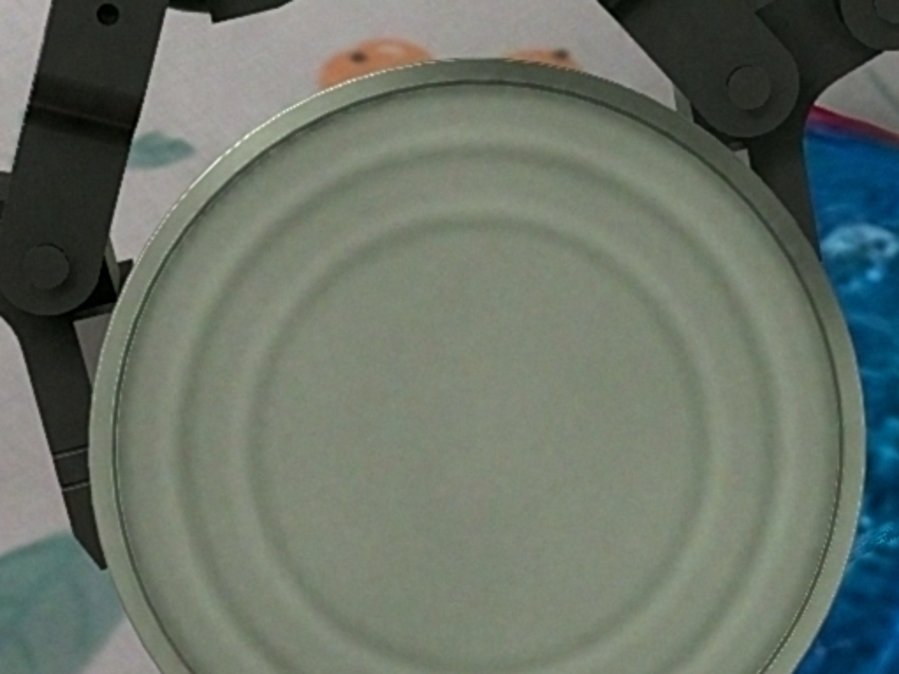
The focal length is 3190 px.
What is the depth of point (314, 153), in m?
0.271
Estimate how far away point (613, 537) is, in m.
0.272
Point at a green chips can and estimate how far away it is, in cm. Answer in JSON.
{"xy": [423, 537], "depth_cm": 27.2}
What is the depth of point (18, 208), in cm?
35.4
